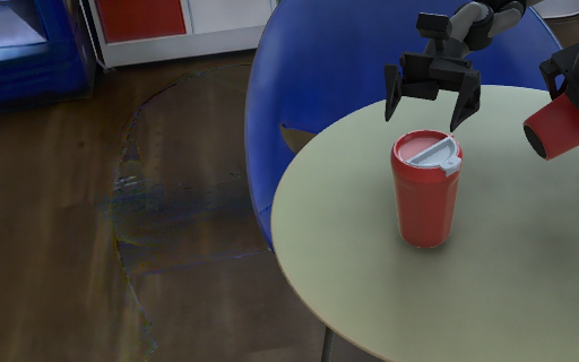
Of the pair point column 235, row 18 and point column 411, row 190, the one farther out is point column 235, row 18.
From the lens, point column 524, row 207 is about 1.123 metres away.
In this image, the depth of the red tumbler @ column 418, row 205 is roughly 1.021 metres.
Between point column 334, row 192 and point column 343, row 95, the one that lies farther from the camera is point column 343, row 95.
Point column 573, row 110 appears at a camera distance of 1.087 metres.
